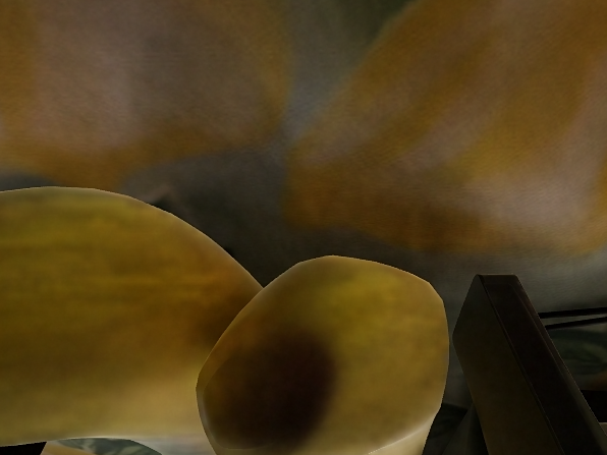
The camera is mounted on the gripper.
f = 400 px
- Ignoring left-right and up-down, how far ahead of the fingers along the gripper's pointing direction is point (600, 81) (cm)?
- 0.7 centimeters from the fingertips.
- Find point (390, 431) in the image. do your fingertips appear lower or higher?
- In the image, the fingertips appear higher than point (390, 431).
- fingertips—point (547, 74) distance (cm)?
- Around 6.3 centimeters to point (547, 74).
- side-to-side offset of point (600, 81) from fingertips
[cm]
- Approximately 5.8 centimeters right.
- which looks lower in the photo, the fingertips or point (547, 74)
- In the photo, the fingertips appear lower than point (547, 74).
